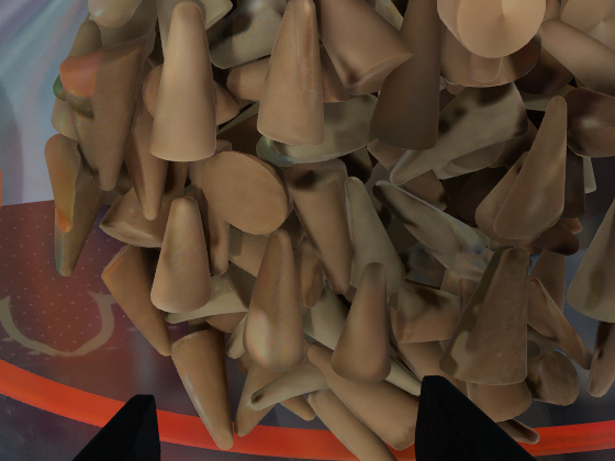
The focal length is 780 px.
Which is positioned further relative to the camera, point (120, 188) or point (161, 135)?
point (120, 188)

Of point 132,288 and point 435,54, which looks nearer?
point 435,54

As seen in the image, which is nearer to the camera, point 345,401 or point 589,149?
point 589,149

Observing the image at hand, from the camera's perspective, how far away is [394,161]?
219mm

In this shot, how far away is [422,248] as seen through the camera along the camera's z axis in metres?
0.246

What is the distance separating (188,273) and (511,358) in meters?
0.091

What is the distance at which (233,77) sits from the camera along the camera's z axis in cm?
21.2

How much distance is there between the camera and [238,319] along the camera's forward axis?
0.258 meters

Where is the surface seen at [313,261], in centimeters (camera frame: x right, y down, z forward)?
(0.2, 0.9, 23.0)

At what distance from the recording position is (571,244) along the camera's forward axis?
24.5 cm

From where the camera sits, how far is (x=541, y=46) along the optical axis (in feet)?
0.679

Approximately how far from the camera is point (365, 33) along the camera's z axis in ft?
0.607

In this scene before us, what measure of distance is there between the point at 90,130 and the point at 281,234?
5.9cm

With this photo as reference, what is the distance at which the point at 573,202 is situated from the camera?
0.739 ft

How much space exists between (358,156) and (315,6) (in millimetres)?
55

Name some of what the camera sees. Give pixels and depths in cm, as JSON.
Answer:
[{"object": "tan cone", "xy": [287, 350], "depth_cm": 22.8}, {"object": "brown cone", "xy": [487, 319], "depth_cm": 20.8}]

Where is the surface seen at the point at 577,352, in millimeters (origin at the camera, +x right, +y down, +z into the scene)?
(80, 36, 235)

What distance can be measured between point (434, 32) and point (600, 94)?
53mm
